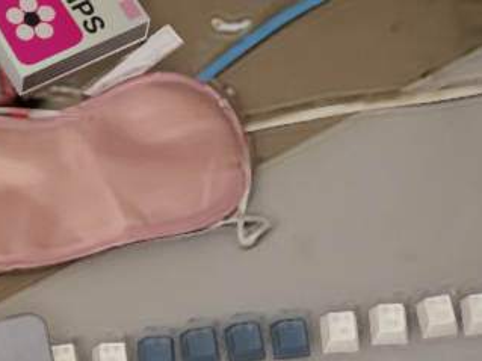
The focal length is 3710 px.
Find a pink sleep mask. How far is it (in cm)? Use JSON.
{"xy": [24, 182], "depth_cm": 183.1}
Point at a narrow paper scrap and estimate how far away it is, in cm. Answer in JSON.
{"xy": [169, 40], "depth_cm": 186.6}
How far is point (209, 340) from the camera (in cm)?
181.1
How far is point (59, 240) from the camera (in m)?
1.825
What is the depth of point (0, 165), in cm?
183.3
